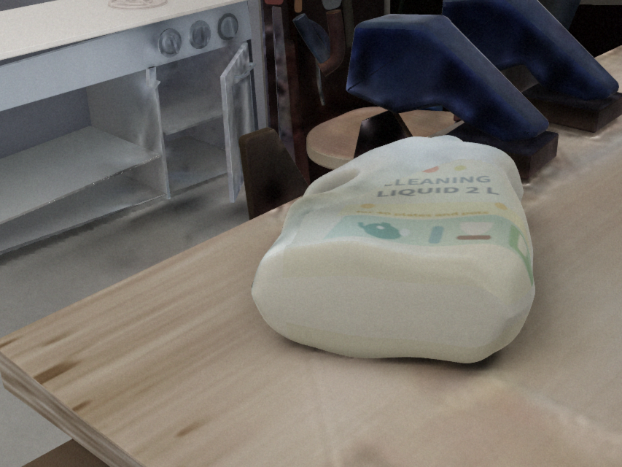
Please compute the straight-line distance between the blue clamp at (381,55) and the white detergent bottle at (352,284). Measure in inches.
5.1
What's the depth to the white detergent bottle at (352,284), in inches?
7.6
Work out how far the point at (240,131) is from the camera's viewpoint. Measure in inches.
73.9
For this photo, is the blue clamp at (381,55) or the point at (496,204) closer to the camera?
point at (496,204)
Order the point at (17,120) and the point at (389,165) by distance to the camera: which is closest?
point at (389,165)
